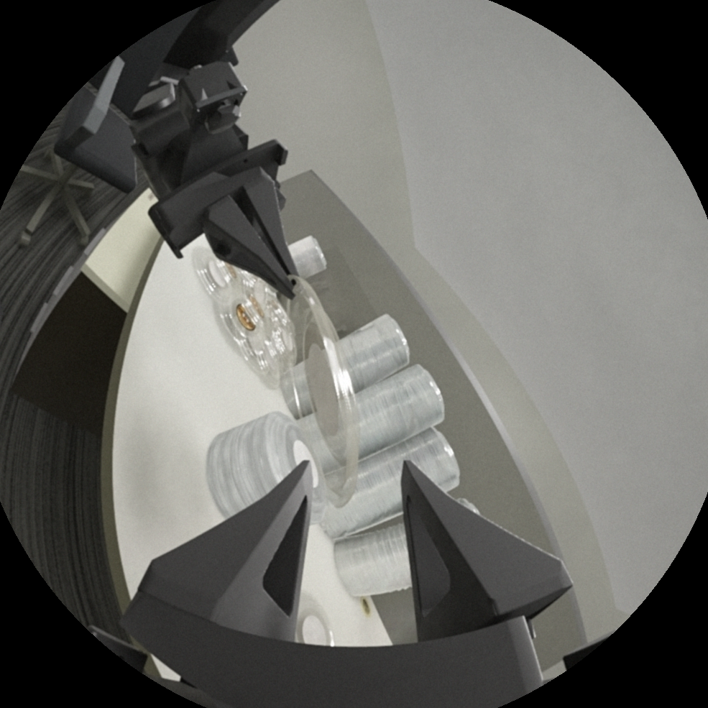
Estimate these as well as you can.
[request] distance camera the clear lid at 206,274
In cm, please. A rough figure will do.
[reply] Its depth is about 44 centimetres.
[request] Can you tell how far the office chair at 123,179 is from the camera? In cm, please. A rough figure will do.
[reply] The office chair at 123,179 sits about 55 centimetres away.
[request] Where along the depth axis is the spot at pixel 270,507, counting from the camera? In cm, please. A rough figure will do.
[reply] That's 6 centimetres.
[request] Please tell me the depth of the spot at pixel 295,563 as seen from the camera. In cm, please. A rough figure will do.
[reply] It's 7 centimetres away.
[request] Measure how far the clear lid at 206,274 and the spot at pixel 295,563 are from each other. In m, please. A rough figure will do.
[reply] I get 0.51 metres.
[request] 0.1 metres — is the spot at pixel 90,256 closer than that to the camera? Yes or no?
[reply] no
